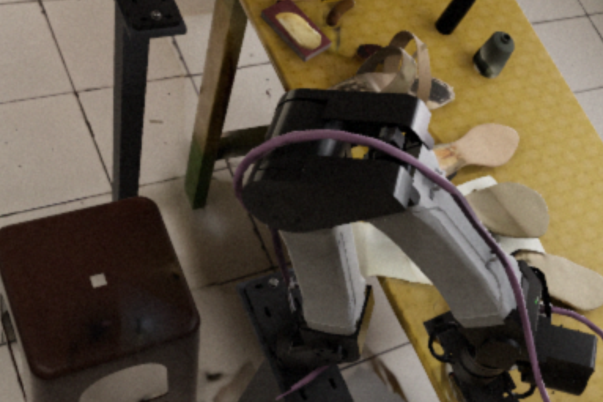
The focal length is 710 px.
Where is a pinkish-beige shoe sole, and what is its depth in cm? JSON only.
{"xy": [492, 137], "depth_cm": 111.1}
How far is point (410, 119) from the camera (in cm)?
50.4
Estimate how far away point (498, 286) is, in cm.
59.5
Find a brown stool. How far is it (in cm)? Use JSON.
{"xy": [137, 257], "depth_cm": 118.3}
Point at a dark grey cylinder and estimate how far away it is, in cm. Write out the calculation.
Location: (496, 44)
Edges: (478, 73), (511, 36)
Apparent span = √((511 − 478)² + (73 − 36)²) = 50 px
Physical span ≈ 7.6 cm
Distance = focal length × physical span ÷ apparent span = 710 × 7.6 ÷ 50 = 107.9 cm
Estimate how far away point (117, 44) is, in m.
1.131
